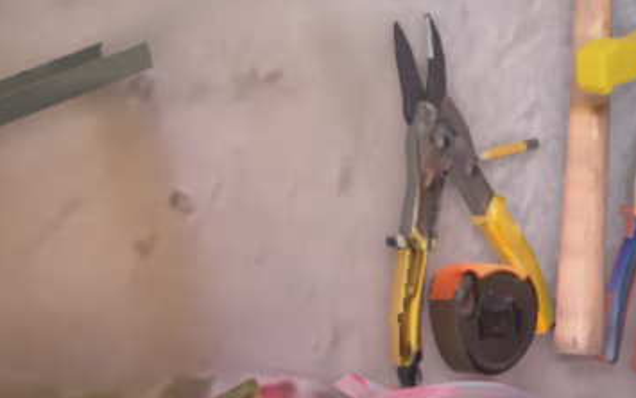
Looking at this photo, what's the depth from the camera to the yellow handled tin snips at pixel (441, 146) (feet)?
7.4
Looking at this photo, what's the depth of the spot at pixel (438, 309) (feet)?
7.4
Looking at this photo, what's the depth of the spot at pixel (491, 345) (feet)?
7.4
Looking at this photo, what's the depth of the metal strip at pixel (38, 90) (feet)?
6.5
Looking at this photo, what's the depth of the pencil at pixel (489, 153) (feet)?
7.5
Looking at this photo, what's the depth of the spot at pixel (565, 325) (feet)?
7.6
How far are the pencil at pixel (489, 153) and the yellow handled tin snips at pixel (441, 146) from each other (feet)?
0.2
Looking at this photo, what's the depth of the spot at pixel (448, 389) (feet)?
6.9
